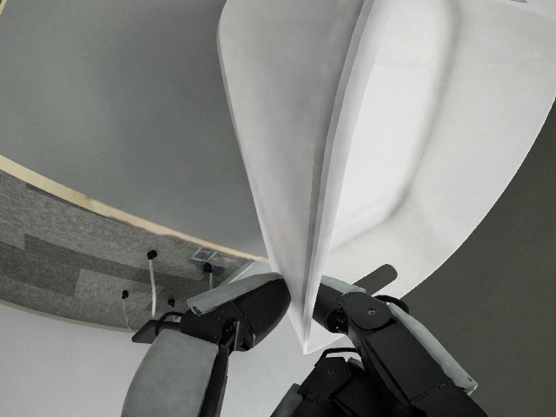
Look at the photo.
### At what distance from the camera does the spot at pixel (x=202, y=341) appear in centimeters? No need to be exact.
Its depth is about 7 cm.

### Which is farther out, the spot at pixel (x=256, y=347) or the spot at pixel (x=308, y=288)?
That would be the spot at pixel (x=256, y=347).

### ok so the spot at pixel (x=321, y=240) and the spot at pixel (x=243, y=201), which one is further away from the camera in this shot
The spot at pixel (x=243, y=201) is deeper.

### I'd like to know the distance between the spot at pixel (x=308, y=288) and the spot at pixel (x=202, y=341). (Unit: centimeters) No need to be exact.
approx 5 cm

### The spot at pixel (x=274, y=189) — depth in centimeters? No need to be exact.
Approximately 6 cm.

